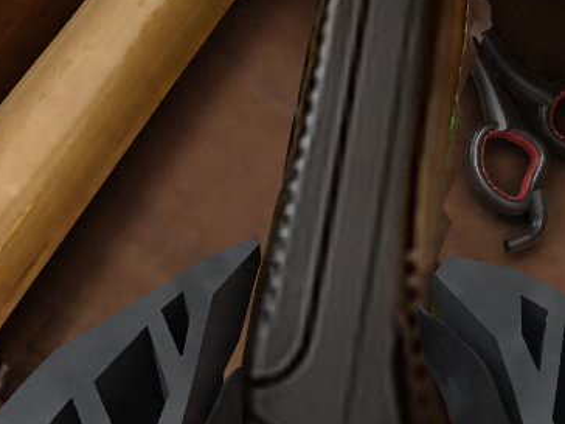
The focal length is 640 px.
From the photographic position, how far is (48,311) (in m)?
0.250

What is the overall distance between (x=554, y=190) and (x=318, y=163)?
19.2cm

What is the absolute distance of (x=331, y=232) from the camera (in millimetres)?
101

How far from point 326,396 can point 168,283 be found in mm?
29

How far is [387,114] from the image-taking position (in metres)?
0.101

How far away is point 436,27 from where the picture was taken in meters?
0.102

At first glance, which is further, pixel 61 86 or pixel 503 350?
pixel 61 86

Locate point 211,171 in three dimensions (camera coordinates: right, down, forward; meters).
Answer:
(-0.028, -0.017, 0.261)

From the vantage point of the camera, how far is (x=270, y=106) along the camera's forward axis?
0.872 feet

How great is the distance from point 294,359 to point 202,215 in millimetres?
163

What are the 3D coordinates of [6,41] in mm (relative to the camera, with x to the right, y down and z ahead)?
(-104, -65, 246)

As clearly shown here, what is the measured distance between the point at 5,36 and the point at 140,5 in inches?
2.26

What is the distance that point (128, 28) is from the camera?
0.731 ft

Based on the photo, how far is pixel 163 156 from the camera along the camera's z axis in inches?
10.29

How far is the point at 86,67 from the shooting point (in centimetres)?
21.9

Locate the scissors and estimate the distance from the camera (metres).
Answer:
(491, 62), 0.264 metres

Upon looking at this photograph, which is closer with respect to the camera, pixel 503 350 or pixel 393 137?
pixel 503 350
